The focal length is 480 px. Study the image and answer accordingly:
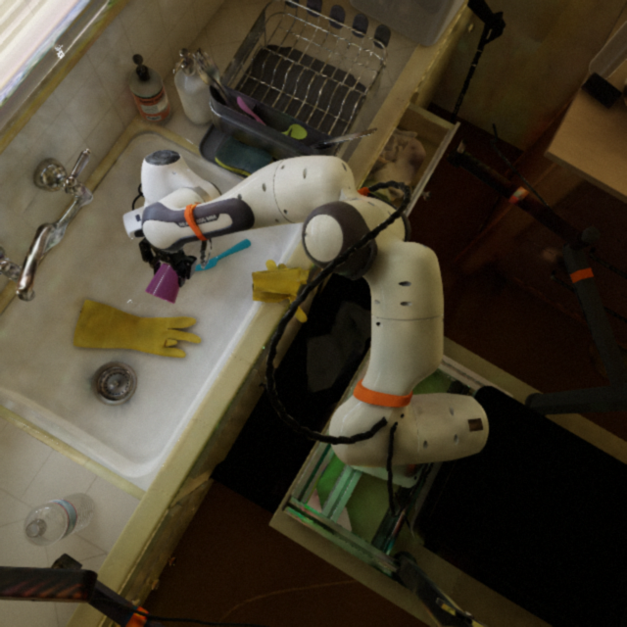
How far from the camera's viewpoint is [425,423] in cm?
73.3

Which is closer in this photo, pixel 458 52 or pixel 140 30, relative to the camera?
pixel 140 30

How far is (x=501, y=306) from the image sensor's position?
2119mm

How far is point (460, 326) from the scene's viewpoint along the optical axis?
2.083 m

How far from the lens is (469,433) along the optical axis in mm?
738

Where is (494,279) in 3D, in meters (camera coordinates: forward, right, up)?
(2.146, 0.809, 0.151)

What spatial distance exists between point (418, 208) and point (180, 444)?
160.4 centimetres

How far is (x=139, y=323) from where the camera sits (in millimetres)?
1225

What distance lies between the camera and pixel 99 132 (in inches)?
42.87

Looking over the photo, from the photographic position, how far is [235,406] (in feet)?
3.850

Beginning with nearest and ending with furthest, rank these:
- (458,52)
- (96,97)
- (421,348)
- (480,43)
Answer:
1. (421,348)
2. (96,97)
3. (480,43)
4. (458,52)

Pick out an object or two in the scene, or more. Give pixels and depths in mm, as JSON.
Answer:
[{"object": "water bottle", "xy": [77, 516], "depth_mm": 881}, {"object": "dish rack", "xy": [319, 99], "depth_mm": 1192}, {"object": "faucet spout", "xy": [37, 250], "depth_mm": 903}, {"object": "purple cup", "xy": [167, 290], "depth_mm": 1168}, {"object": "yellow glove", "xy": [123, 325], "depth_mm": 1226}]

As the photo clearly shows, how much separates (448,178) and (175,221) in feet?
5.566

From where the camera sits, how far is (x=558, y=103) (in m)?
1.989

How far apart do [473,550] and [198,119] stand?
3.660ft

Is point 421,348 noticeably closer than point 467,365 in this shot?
Yes

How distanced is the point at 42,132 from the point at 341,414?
78.8cm

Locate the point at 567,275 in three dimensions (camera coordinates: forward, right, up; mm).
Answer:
(1760, 933, 138)
